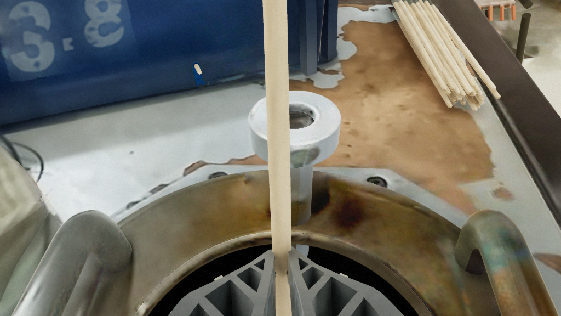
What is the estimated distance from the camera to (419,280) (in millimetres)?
183

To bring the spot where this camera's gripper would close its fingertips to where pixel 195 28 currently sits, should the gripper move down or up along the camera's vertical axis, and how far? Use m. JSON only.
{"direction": "up", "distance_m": 0.137}

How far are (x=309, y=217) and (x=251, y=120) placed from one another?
0.066m

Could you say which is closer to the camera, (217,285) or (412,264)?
(217,285)

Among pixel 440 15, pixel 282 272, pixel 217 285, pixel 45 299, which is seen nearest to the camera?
pixel 217 285

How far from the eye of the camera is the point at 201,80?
360 millimetres

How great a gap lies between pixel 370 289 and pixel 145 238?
149mm

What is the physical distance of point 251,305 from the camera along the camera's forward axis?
0.252ft

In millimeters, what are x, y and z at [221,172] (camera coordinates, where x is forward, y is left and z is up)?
(285, 40, -10)

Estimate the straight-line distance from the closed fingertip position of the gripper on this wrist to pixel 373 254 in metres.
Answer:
0.086

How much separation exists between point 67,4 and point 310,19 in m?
0.181

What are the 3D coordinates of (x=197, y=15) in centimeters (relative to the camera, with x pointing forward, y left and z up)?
(32.6, 6.5, 11.1)

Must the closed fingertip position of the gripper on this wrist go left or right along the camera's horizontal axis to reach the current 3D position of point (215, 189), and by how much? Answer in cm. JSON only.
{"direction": "left", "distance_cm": 3.6}

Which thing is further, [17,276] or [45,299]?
[17,276]

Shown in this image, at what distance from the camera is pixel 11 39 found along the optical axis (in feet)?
0.968

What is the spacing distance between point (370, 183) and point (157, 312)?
129mm

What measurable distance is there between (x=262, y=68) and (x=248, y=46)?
0.025 meters

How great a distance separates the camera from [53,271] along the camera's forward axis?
143 millimetres

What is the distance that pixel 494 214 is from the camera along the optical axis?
162mm

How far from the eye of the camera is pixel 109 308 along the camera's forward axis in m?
0.175

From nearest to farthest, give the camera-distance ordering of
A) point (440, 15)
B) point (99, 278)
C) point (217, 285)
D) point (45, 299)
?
1. point (217, 285)
2. point (45, 299)
3. point (99, 278)
4. point (440, 15)

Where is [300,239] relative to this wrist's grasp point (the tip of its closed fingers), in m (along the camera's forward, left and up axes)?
(0.088, -0.009, -0.007)

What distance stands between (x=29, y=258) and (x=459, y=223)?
24.4 cm

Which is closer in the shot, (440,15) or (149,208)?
(149,208)

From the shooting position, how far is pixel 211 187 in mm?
226

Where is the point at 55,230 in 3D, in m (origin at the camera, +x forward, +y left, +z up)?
(0.241, 0.130, -0.042)

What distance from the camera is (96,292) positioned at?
0.181 metres
